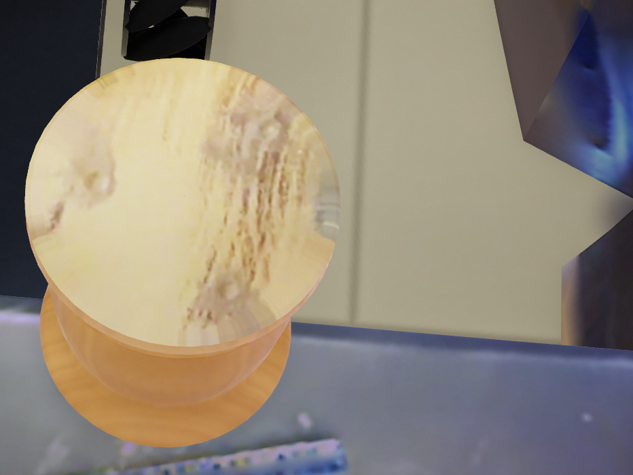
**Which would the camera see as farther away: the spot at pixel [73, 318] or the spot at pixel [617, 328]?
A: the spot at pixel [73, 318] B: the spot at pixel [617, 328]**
B

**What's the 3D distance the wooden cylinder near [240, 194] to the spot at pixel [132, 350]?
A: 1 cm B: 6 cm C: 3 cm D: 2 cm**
B

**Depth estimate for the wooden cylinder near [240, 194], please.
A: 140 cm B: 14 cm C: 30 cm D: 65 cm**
D

